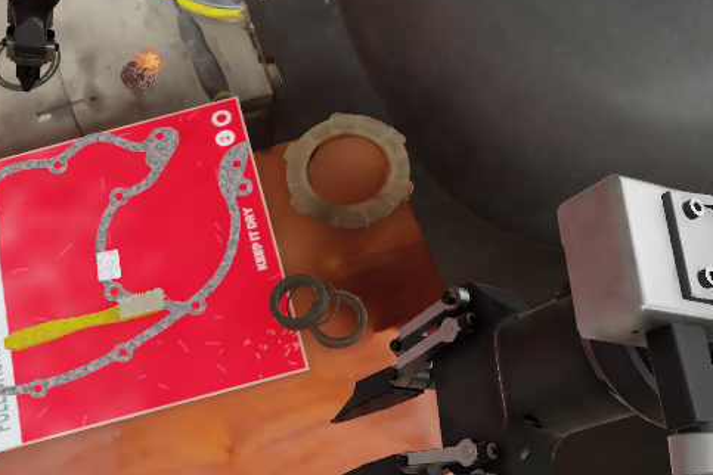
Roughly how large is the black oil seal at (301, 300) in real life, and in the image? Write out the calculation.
Actual span ≈ 4.0 cm
Edge pixels: (272, 315), (324, 289)
Span in the image = √((324 − 272)² + (315 − 289)²) = 58 px
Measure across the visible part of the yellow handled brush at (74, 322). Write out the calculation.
Actual span ≈ 11.9 cm
Edge pixels: (4, 343), (163, 297)
Span in the image = √((163 − 4)² + (343 − 297)²) = 166 px
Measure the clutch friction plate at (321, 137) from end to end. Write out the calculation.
Actual span ≈ 9.1 cm
Edge pixels: (288, 181), (408, 162)
Span in the image = √((408 − 288)² + (181 − 162)²) = 121 px
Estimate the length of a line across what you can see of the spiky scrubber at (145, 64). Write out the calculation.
Actual span ≈ 4.2 cm
Edge pixels: (125, 85), (157, 53)
Span in the image = √((157 − 125)² + (85 − 53)²) = 45 px
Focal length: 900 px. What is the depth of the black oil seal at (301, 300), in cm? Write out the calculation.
Depth = focal length × actual span / span in the image = 900 × 4.0 / 58 = 62.1 cm
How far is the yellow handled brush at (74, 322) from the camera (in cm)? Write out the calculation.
Depth = focal length × actual span / span in the image = 900 × 11.9 / 166 = 64.5 cm
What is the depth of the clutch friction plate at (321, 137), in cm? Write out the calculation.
Depth = focal length × actual span / span in the image = 900 × 9.1 / 121 = 67.7 cm
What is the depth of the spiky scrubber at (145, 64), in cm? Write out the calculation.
Depth = focal length × actual span / span in the image = 900 × 4.2 / 45 = 84.0 cm
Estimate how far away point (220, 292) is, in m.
0.647
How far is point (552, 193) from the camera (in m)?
0.694
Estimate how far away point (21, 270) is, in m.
0.669
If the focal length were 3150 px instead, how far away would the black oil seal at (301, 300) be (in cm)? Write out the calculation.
Depth = focal length × actual span / span in the image = 3150 × 4.0 / 58 = 217.2 cm
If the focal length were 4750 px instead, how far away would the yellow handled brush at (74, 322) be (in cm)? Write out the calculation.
Depth = focal length × actual span / span in the image = 4750 × 11.9 / 166 = 340.5 cm
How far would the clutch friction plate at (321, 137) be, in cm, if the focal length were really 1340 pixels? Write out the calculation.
Depth = focal length × actual span / span in the image = 1340 × 9.1 / 121 = 100.8 cm
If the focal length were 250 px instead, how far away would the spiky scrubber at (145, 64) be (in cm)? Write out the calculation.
Depth = focal length × actual span / span in the image = 250 × 4.2 / 45 = 23.3 cm
